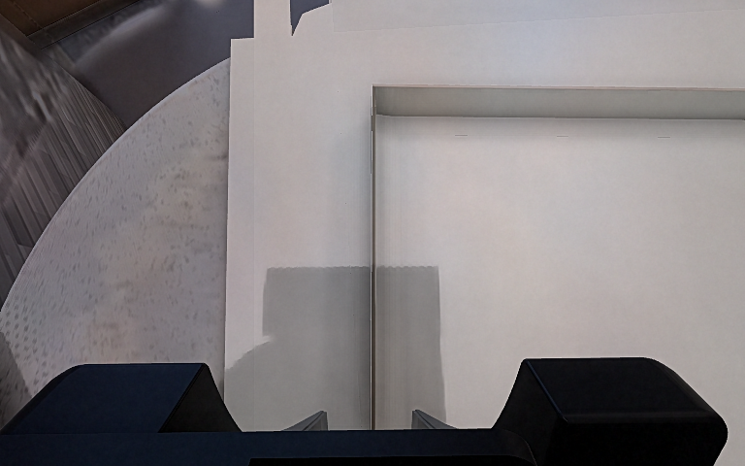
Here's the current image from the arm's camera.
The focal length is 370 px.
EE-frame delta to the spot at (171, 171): left 12.7 centimetres / up 7.0 centimetres / forward 12.8 centimetres
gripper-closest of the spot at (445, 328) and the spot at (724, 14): the spot at (445, 328)
